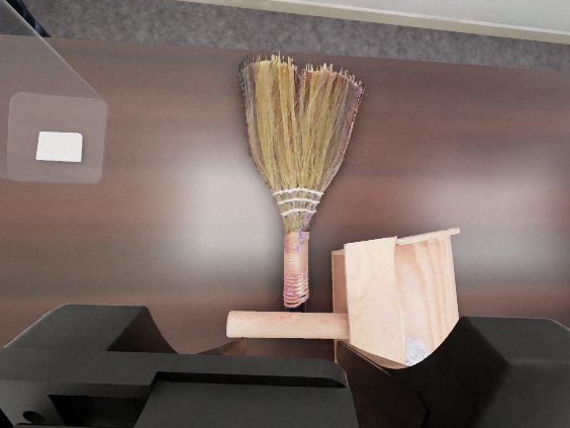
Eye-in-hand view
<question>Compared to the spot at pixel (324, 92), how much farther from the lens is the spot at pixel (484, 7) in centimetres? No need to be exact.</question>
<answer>84</answer>
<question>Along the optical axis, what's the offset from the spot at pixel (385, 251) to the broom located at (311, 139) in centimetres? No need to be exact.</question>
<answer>5</answer>
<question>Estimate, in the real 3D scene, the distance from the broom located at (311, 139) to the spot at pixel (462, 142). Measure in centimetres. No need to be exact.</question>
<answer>22</answer>
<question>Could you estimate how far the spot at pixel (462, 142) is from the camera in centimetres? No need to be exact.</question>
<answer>33</answer>
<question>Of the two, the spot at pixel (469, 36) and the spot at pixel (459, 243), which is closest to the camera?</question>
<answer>spot at pixel (459, 243)</answer>
